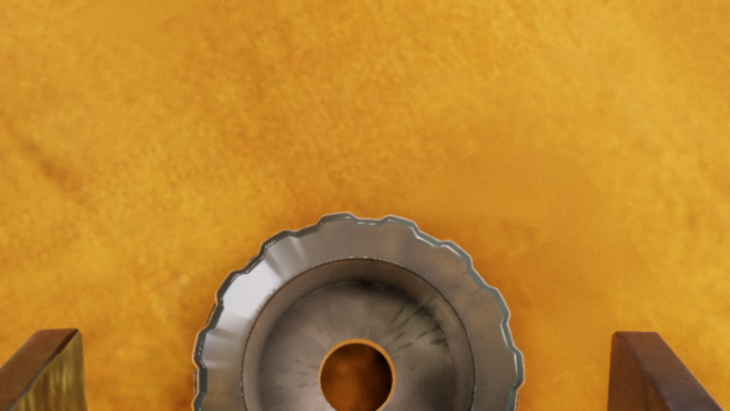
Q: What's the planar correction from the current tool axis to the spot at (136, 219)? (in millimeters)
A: The sideways and vertical offset from the gripper's axis to the spot at (136, 219) is 46 millimetres left and 15 millimetres up.
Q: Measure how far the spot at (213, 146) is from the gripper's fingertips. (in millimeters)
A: Right now, the spot at (213, 146) is 62 millimetres from the gripper tips.
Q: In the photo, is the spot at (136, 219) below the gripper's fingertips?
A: No.
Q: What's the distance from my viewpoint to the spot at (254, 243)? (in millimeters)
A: In this image, the depth of the spot at (254, 243) is roughly 184 millimetres.
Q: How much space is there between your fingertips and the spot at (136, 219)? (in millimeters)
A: The spot at (136, 219) sits 61 millimetres from the gripper's fingertips.
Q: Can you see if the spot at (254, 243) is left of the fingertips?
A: Yes.
